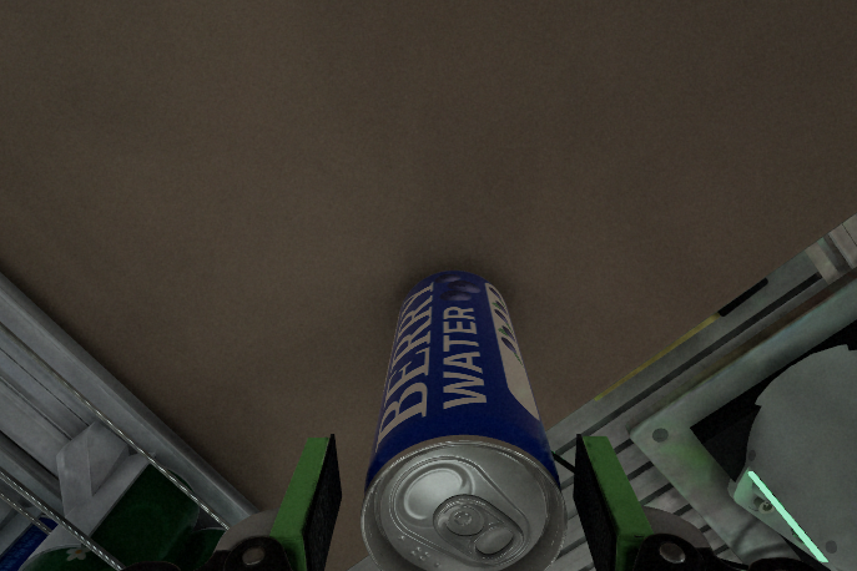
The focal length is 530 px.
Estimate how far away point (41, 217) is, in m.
0.24
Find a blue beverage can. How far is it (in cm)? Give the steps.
Location: (502, 498)
Endpoints: (375, 430), (545, 430)
Apparent size = 545 − 375 = 170 px
Physical size ≈ 4.6 cm
Distance = focal length × physical size / apparent size = 530 × 4.6 / 170 = 14.3 cm
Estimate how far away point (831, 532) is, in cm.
32.9
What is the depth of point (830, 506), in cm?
33.1
